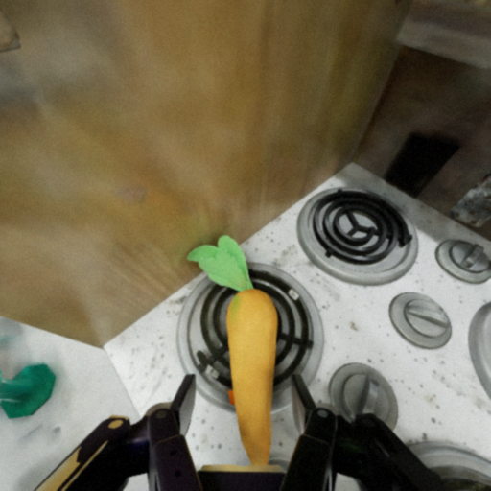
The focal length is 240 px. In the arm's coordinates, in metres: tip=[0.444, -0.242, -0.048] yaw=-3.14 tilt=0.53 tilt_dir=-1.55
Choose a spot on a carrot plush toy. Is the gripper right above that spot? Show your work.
Carrot plush toy: at (249, 313)
Going straight down, the gripper lands at: (243, 385)
Offset right in the picture ~ 0.004 m
Offset up in the picture ~ 0.045 m
Picture right, in the arm's axes = (cos(yaw), sin(yaw)) = (cos(-3.14), sin(-3.14)) = (-1.000, -0.002)
Picture up, in the arm's axes = (-sin(yaw), cos(yaw)) = (0.002, -1.000)
Move = offset right * picture right + offset up * picture up = 0.004 * (-1.000, -0.002) + 0.045 * (0.002, -1.000) = (-0.004, -0.045) m
Target = tip + move = (0.444, -0.242) + (-0.004, -0.045) = (0.440, -0.287) m
Length of the move = sqrt((-0.004)**2 + (-0.045)**2) = 0.045 m
Lined up (within 0.02 m)? 0.045 >= 0.02, so no
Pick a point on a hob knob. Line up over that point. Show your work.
Hob knob: at (434, 326)
Going straight down, the gripper lands at: (243, 385)
Offset right in the picture ~ 0.170 m
Offset up in the picture ~ 0.046 m
Picture right, in the arm's axes = (cos(yaw), sin(yaw)) = (cos(-3.14), sin(-3.14)) = (-1.000, -0.002)
Picture up, in the arm's axes = (-sin(yaw), cos(yaw)) = (0.002, -1.000)
Move = offset right * picture right + offset up * picture up = 0.170 * (-1.000, -0.002) + 0.046 * (0.002, -1.000) = (-0.170, -0.046) m
Target = tip + move = (0.444, -0.242) + (-0.170, -0.046) = (0.274, -0.288) m
Length of the move = sqrt((-0.170)**2 + (-0.046)**2) = 0.176 m
Already lined up (within 0.02 m)? 0.176 >= 0.02, so no
